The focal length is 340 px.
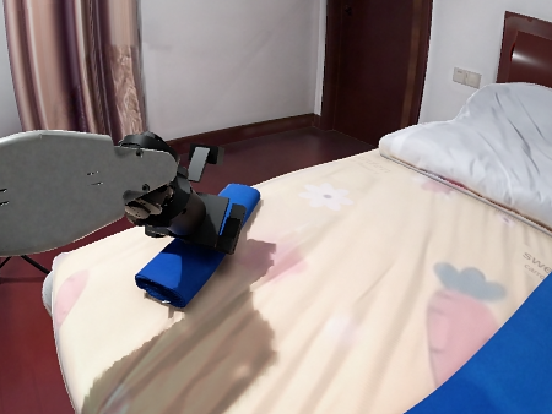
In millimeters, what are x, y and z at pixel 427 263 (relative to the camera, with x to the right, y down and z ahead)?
(241, 88, 491)

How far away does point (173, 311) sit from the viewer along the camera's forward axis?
37.8 centimetres

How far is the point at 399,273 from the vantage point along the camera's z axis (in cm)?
46.8

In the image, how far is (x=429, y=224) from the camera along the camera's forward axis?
58.7 centimetres

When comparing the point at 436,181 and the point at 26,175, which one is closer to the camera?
the point at 26,175

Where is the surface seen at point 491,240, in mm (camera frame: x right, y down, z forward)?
(418, 63, 557)

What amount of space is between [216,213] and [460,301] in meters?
0.37

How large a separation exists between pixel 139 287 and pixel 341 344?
256mm

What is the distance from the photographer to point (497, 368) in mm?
316

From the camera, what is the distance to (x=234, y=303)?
39.9 cm

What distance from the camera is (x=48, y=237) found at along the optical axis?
19.8 cm

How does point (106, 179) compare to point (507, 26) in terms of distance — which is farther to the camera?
point (507, 26)

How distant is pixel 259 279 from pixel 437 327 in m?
0.25

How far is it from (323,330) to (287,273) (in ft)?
0.34

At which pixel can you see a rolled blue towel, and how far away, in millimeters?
(171,272), 388 millimeters

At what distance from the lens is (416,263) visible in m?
0.49

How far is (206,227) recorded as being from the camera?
40.5cm

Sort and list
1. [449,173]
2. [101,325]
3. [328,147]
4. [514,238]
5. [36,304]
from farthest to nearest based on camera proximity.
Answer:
[328,147] → [36,304] → [449,173] → [514,238] → [101,325]
